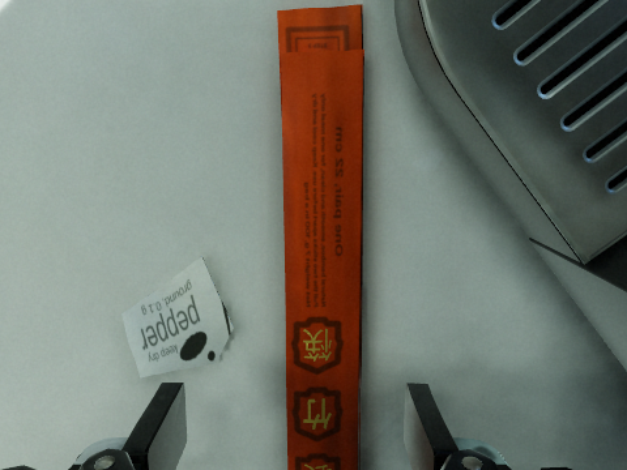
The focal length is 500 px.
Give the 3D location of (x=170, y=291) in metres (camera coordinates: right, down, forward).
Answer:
(-0.053, 0.021, 0.183)

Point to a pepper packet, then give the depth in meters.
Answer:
[171,332], 0.186 meters

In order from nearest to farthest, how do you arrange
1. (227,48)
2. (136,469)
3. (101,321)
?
(136,469)
(227,48)
(101,321)

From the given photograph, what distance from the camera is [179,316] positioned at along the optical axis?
0.606 feet

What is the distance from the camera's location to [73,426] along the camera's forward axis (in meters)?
0.20

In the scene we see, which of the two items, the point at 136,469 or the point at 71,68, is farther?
the point at 71,68

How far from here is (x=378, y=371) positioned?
190 millimetres

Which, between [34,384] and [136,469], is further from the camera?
[34,384]

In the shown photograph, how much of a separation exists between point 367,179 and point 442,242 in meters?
0.04

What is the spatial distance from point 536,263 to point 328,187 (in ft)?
0.26

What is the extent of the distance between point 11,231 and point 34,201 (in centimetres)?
1.5

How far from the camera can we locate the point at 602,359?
187 mm

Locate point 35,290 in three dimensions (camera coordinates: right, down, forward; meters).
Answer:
(-0.104, 0.021, 0.185)

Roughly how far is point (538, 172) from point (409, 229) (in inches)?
2.13

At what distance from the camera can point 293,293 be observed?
0.576 feet

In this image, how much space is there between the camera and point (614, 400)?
0.19 metres

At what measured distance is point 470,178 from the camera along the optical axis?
0.573 ft

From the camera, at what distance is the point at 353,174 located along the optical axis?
6.63 inches

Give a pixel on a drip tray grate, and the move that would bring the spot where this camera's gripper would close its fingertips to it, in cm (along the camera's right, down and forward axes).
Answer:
(561, 191), offset (7.3, -6.8, -3.7)
